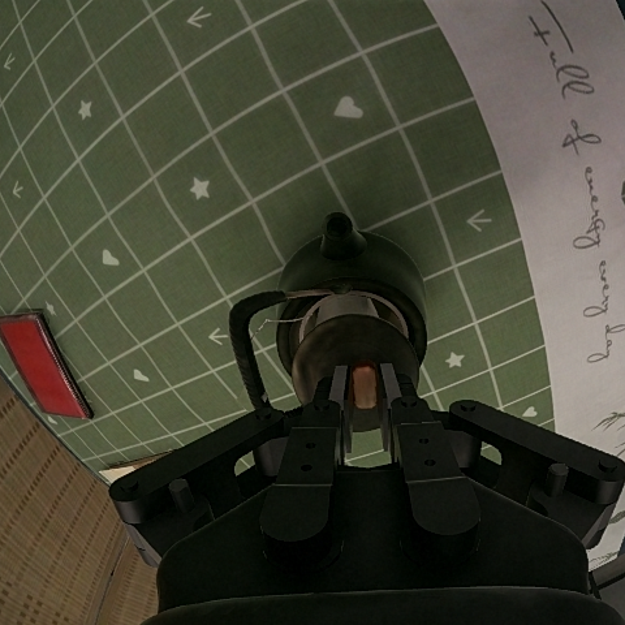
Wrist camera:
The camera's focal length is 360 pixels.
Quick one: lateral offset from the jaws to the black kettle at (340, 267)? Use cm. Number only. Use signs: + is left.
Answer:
1.1
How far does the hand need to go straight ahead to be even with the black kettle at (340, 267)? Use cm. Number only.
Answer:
3.0
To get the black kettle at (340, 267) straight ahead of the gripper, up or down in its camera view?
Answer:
up
